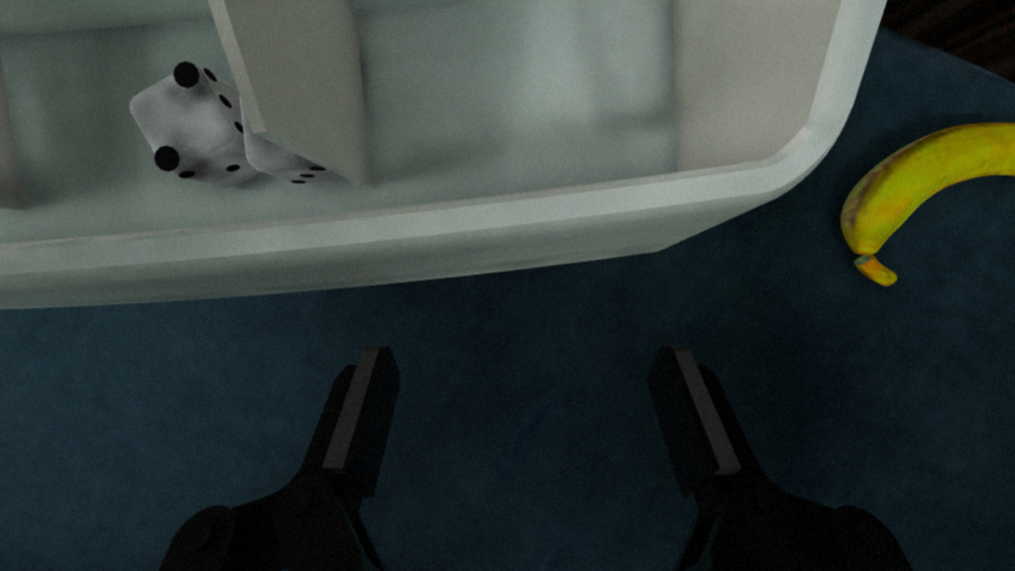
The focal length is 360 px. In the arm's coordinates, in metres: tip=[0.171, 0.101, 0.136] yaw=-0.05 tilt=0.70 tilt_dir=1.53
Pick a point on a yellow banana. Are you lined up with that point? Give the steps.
Yellow banana: at (935, 166)
Spot straight below the gripper: (516, 300)
Error right in the image: about 0.251 m
Error up in the image: about 0.085 m
Image right, in the arm's axes = (cos(yaw), sin(yaw)) = (cos(-0.05), sin(-0.05)) = (0.999, -0.050)
Image up, in the arm's axes = (-sin(yaw), cos(yaw)) = (0.050, 0.999)
Move = error right * image right + error up * image up = 0.251 * (0.999, -0.050) + 0.085 * (0.050, 0.999) = (0.255, 0.072) m
Target = tip + move = (0.171, 0.101) + (0.255, 0.072) = (0.426, 0.173) m
Distance to move = sqrt(0.255^2 + 0.072^2) = 0.265 m
Lined up (within 0.02 m)? 0.265 >= 0.02, so no
